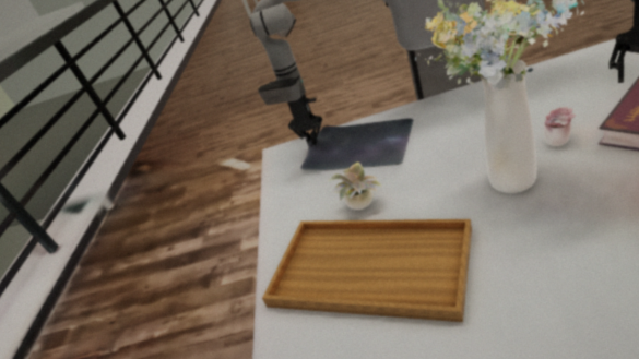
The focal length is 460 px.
Estimate the camera's range to the small potted plant at pixel column 352, row 184. Report lengths in inches. 36.5 inches
What distance separates the wooden tray at pixel column 328, row 304 from the camera (inches)? 29.8 inches
The point at column 452, row 0 or the dark rectangular sheet at pixel column 335, row 142: which one is farther away from the camera? the dark rectangular sheet at pixel column 335, row 142
